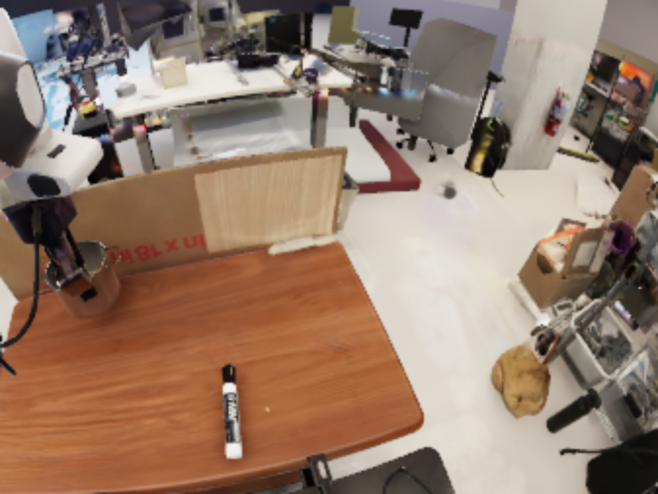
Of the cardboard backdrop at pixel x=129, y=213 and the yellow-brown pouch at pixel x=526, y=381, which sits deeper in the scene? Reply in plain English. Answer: It would be the yellow-brown pouch.
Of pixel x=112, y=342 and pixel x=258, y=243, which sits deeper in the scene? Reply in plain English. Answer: It would be pixel x=258, y=243.
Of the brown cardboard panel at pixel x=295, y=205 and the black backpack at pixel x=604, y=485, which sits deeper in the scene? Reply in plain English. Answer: It would be the black backpack.
